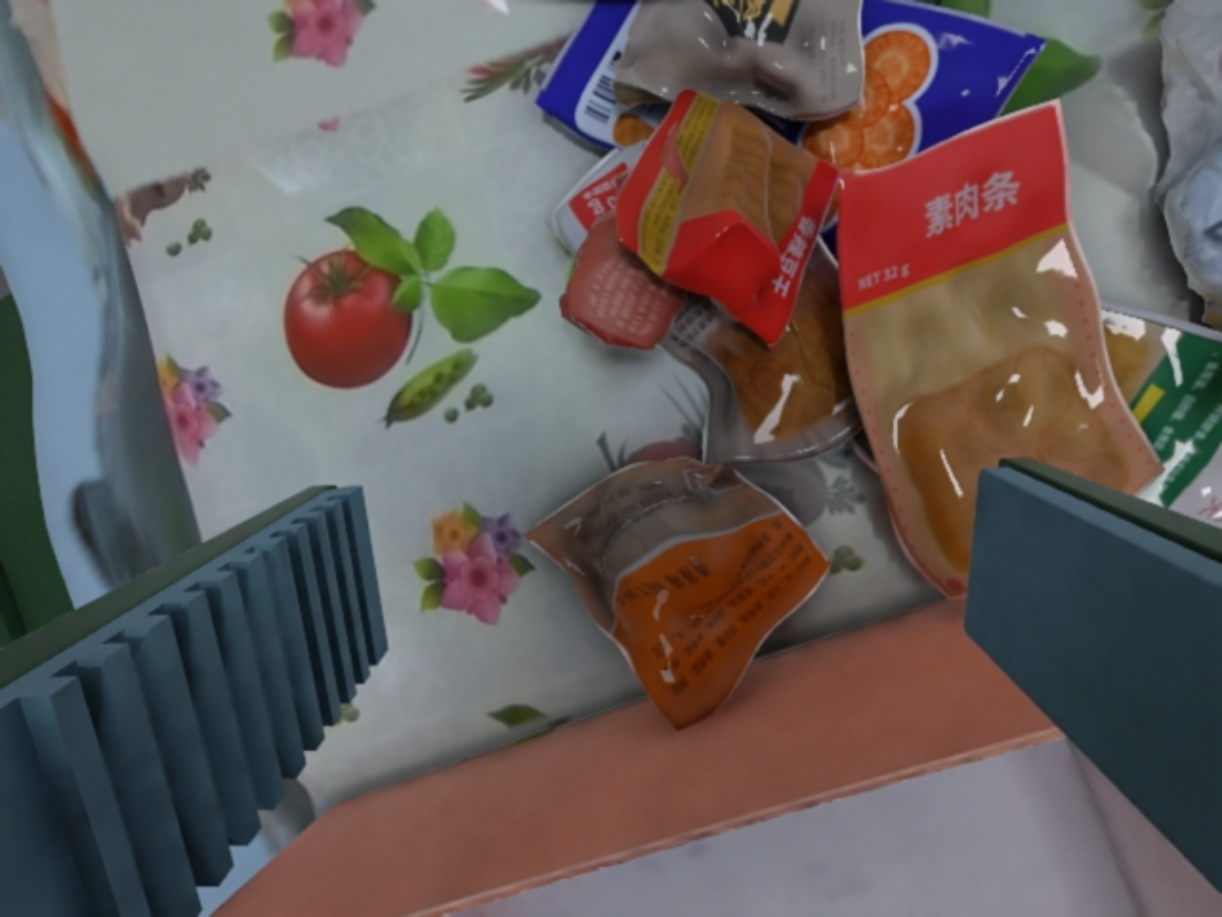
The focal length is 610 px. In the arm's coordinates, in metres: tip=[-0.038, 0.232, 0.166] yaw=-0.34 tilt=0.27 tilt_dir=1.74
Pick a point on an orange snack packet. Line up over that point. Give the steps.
Orange snack packet: pixel (703, 589)
Going straight down, the gripper lands at: (705, 483)
Error right in the picture: about -0.001 m
Error up in the picture: about -0.040 m
Picture right, in the arm's axes = (cos(yaw), sin(yaw)) = (cos(-0.34), sin(-0.34)) = (0.943, -0.333)
Picture up, in the arm's axes = (-sin(yaw), cos(yaw)) = (0.333, 0.943)
Move = error right * picture right + error up * picture up = -0.001 * (0.943, -0.333) + (-0.040) * (0.333, 0.943) = (-0.014, -0.037) m
Target = tip + move = (-0.038, 0.232) + (-0.014, -0.037) = (-0.052, 0.195) m
Length of the move = sqrt((-0.014)^2 + (-0.037)^2) = 0.040 m
Lined up before the move (within 0.02 m)? 0.040 >= 0.02, so no
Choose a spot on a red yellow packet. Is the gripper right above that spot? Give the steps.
Red yellow packet: pixel (743, 201)
Going straight down, the gripper lands at: (705, 483)
Error right in the picture: about 0.017 m
Error up in the picture: about 0.093 m
Picture right, in the arm's axes = (cos(yaw), sin(yaw)) = (cos(-0.34), sin(-0.34)) = (0.943, -0.333)
Picture up, in the arm's axes = (-sin(yaw), cos(yaw)) = (0.333, 0.943)
Move = error right * picture right + error up * picture up = 0.017 * (0.943, -0.333) + 0.093 * (0.333, 0.943) = (0.047, 0.082) m
Target = tip + move = (-0.038, 0.232) + (0.047, 0.082) = (0.009, 0.314) m
Length of the move = sqrt(0.047^2 + 0.082^2) = 0.095 m
Lined up (within 0.02 m)? 0.095 >= 0.02, so no
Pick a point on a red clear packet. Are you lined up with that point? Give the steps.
Red clear packet: pixel (936, 274)
Going straight down, the gripper lands at: (705, 483)
Error right in the picture: about 0.082 m
Error up in the picture: about 0.069 m
Picture right, in the arm's axes = (cos(yaw), sin(yaw)) = (cos(-0.34), sin(-0.34)) = (0.943, -0.333)
Picture up, in the arm's axes = (-sin(yaw), cos(yaw)) = (0.333, 0.943)
Move = error right * picture right + error up * picture up = 0.082 * (0.943, -0.333) + 0.069 * (0.333, 0.943) = (0.100, 0.038) m
Target = tip + move = (-0.038, 0.232) + (0.100, 0.038) = (0.062, 0.270) m
Length of the move = sqrt(0.100^2 + 0.038^2) = 0.107 m
Lined up (within 0.02 m)? 0.107 >= 0.02, so no
